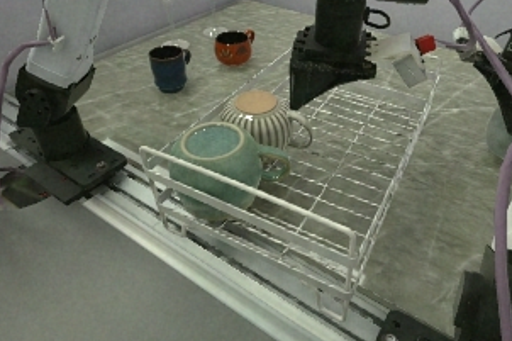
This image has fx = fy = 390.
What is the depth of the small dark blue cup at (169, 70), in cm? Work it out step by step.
Actual size ≈ 9.6 cm
Opposite edges: (169, 46), (169, 93)
Size in pixels = 93 - 46 = 47 px
Distance from the camera = focal length · actual size / size in pixels = 390 · 9.6 / 47 = 79.7 cm
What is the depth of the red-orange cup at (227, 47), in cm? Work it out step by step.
Actual size ≈ 8.2 cm
Opposite edges: (214, 47), (252, 47)
Size in pixels = 252 - 214 = 38 px
Distance from the camera = focal length · actual size / size in pixels = 390 · 8.2 / 38 = 84.2 cm
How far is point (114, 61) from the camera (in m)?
0.879
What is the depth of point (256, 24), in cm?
108.3
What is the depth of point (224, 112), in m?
0.530
